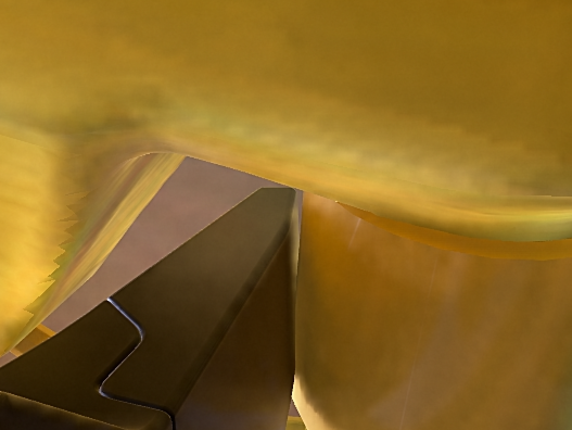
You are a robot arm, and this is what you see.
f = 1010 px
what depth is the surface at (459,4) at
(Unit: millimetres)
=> ~56 millimetres
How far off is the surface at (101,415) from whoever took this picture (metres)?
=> ~0.060 metres
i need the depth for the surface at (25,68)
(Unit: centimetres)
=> ~6.7 centimetres
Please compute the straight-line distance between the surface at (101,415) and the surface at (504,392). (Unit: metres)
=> ~0.042 metres
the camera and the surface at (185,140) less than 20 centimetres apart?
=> yes
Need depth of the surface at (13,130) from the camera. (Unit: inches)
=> ~2.9 inches
